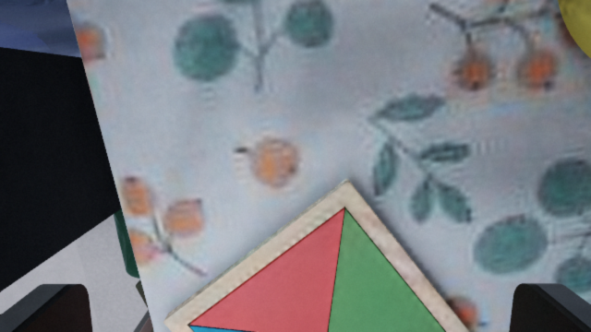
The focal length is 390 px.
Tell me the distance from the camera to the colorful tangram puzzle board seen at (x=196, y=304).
About 0.199 m
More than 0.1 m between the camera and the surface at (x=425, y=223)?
Yes
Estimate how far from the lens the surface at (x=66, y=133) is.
About 0.301 m
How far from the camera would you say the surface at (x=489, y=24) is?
About 0.177 m
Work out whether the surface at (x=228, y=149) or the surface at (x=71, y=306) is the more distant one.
The surface at (x=228, y=149)
